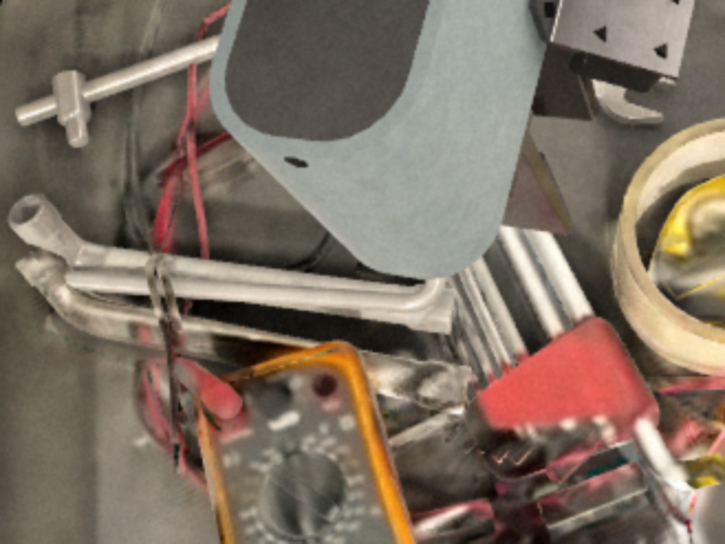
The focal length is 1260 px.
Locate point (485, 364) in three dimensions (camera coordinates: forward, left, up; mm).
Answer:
(503, -49, -37)

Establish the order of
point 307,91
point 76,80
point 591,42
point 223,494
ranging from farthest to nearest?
point 76,80, point 223,494, point 591,42, point 307,91

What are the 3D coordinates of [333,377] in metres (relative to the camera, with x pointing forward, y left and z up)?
(0.492, 0.011, -0.041)

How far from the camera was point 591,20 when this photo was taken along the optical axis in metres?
0.327

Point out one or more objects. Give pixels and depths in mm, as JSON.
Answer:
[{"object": "tan tape roll", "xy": [723, 357], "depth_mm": 474}]

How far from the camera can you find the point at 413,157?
264mm

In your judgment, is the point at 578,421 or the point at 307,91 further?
the point at 578,421

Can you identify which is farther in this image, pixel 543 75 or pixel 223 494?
pixel 223 494

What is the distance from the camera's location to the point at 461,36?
10.59 inches

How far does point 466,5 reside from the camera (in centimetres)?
26.8

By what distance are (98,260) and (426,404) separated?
0.151m

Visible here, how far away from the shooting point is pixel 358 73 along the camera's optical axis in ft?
0.843

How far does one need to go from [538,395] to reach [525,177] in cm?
13.4

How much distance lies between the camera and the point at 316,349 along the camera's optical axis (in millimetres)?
497

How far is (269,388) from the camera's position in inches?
19.50

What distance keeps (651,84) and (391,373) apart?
0.198m

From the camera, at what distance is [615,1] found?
0.329m

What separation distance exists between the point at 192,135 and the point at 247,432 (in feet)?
0.461
